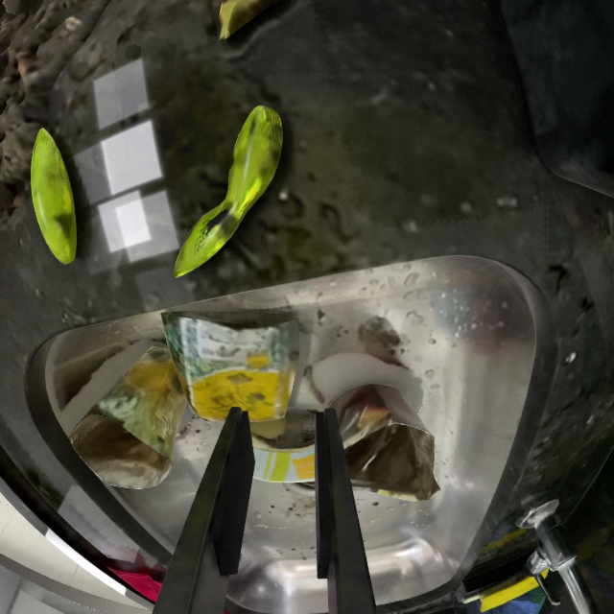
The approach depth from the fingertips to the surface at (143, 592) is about 0.4 inches.
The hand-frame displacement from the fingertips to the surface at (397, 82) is 1.6 inches to the right, 5.1 inches up and 0.9 inches forward.
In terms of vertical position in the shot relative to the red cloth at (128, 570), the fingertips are further up.
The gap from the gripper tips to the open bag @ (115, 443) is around 6.9 inches.
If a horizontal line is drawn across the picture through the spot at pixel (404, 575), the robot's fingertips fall above it.
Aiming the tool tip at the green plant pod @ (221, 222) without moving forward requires 0.7 inches to the left and 3.1 inches up.
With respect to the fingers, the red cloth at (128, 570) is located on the left.
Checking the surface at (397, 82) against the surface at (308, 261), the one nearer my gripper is the surface at (308, 261).
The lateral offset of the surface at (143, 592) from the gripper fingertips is 7.4 inches to the left.
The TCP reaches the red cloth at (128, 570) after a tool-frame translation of 7.0 inches to the left, 9.6 inches down and 0.5 inches forward.
